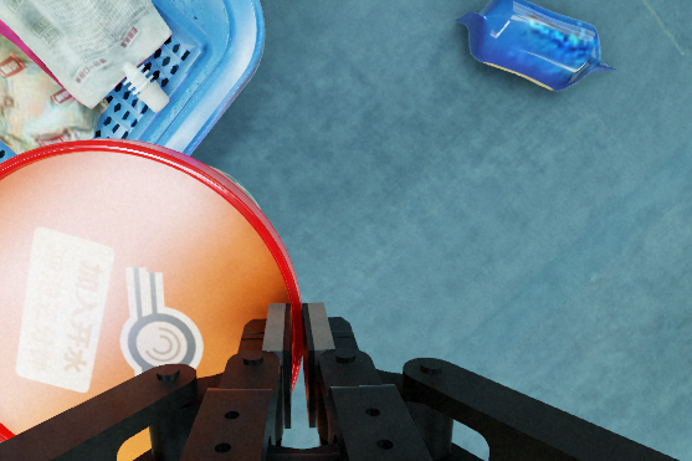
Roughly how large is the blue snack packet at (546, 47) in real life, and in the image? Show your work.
Physical size ≈ 10.4 cm
Endpoints: (461, 16), (607, 70)
Size in the image = √((607 - 461)² + (70 - 16)²) = 156 px
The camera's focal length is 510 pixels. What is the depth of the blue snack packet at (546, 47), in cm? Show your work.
Depth = focal length × physical size / size in the image = 510 × 10.4 / 156 = 34.0 cm
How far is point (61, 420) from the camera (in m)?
0.09
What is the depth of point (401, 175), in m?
0.39
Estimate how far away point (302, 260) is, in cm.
41.0
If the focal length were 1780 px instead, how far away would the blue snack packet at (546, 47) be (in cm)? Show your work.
Depth = focal length × physical size / size in the image = 1780 × 10.4 / 156 = 118.7 cm
